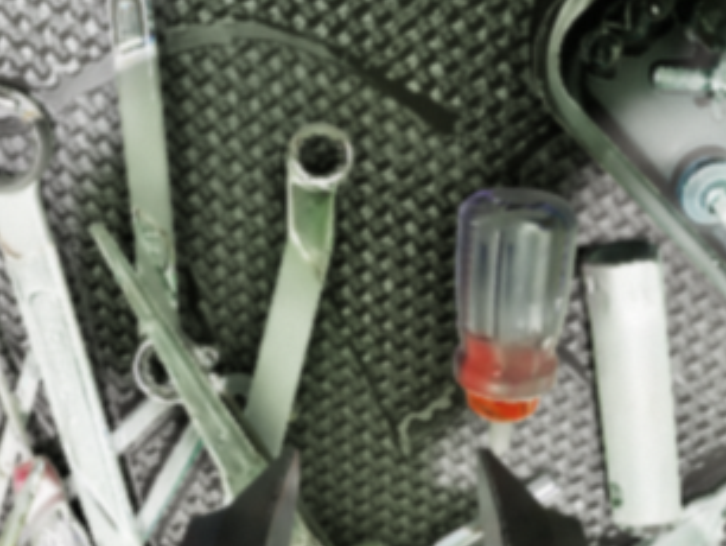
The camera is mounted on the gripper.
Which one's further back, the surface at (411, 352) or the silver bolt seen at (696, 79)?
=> The surface at (411, 352) lies farther out.
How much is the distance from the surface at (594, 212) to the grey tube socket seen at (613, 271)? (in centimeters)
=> Approximately 2.0 cm.
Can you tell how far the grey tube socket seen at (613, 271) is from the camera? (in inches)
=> It's roughly 7.9 in from the lens.
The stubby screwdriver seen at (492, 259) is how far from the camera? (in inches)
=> About 7.6 in.
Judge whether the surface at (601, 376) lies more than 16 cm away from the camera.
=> yes
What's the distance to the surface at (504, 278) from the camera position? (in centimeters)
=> It's about 19.3 cm away.
